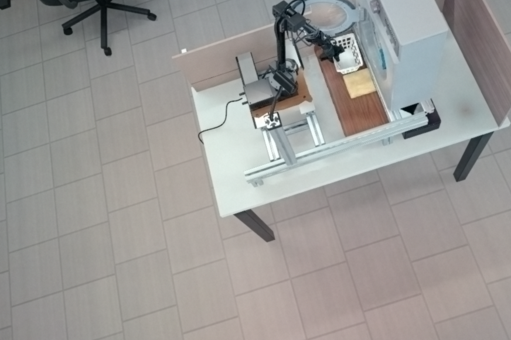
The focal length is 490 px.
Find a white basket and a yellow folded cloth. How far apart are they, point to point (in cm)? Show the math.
White basket: pixel (350, 64), depth ≈ 189.8 cm
Yellow folded cloth: pixel (363, 83), depth ≈ 188.4 cm
Offset in the image plane ≈ 9.2 cm
Depth offset = 189.8 − 188.4 = 1.4 cm
Total distance = √(offset in the image plane² + depth offset²) = √(9.2² + 1.4²) = 9.3 cm
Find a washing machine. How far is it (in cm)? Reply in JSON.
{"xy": [399, 33], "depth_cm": 139.5}
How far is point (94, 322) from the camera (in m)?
2.583
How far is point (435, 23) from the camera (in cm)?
139.0
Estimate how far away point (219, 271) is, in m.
2.584
